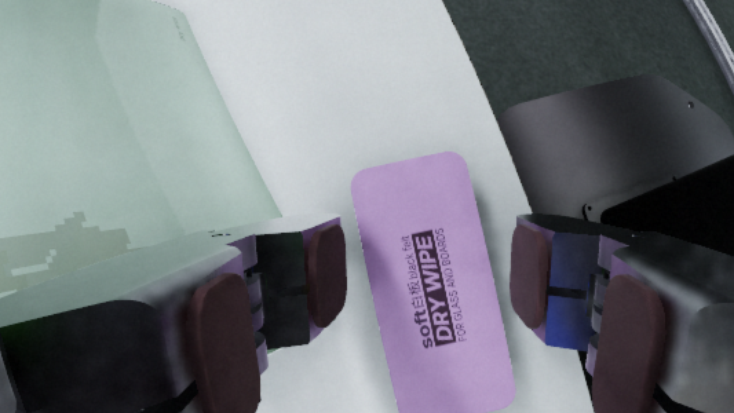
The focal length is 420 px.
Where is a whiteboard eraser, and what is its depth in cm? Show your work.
Position in the image: (445, 371)
Opposite edges: (373, 302), (492, 276)
Size in the image = sqrt((492 - 373)^2 + (302 - 276)^2) = 122 px
True size: about 4.8 cm
Distance = focal length * true size / size in the image = 420 * 4.8 / 122 = 16.5 cm
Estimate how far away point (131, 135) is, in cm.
13.3
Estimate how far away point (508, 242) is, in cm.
19.6
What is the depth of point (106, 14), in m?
0.143
